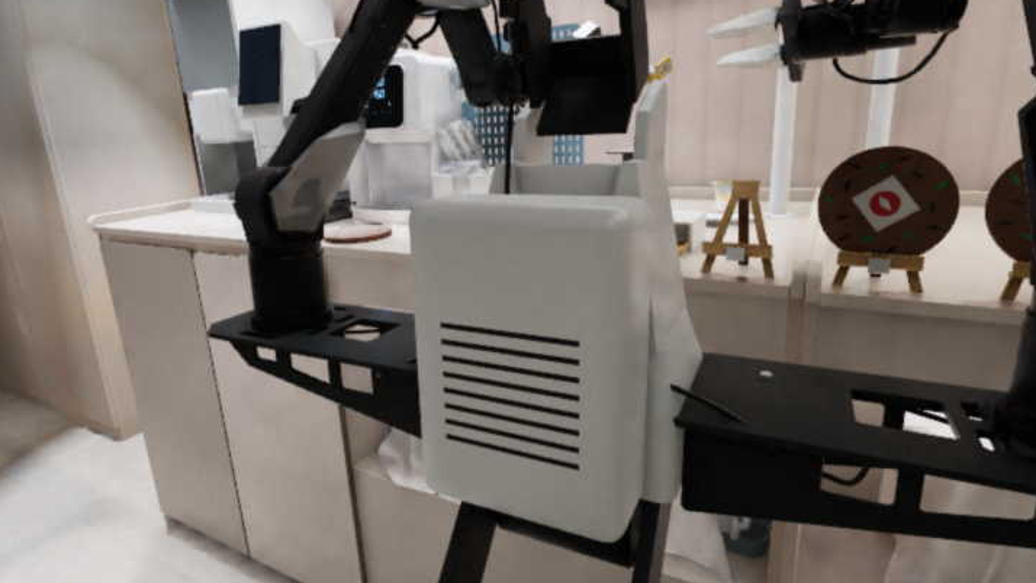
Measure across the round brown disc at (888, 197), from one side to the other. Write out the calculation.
Physical span ≈ 12.5 cm
Opposite edges: (885, 253), (891, 146)
Apparent span = √((891 - 885)² + (253 - 146)²) = 107 px
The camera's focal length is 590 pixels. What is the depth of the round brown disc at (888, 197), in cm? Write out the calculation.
Distance from the camera = focal length × physical span / apparent span = 590 × 12.5 / 107 = 68.9 cm
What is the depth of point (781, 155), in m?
1.109
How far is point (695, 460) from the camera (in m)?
0.436
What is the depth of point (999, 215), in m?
0.628
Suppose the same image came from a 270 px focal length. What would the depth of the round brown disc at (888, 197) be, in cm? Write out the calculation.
Distance from the camera = focal length × physical span / apparent span = 270 × 12.5 / 107 = 31.5 cm
